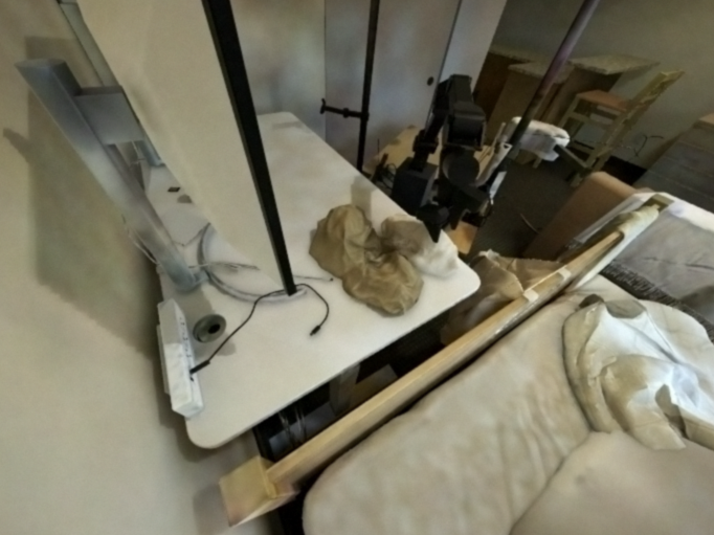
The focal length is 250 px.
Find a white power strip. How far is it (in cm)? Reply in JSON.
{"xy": [180, 343], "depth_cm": 45.7}
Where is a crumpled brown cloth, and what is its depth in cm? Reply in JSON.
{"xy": [370, 257], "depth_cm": 65.6}
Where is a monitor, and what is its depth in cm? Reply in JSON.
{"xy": [183, 84], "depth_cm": 21.6}
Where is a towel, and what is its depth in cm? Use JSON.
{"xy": [643, 216], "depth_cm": 87.2}
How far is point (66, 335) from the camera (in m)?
0.31
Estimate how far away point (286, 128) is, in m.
1.25
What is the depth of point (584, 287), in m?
1.11
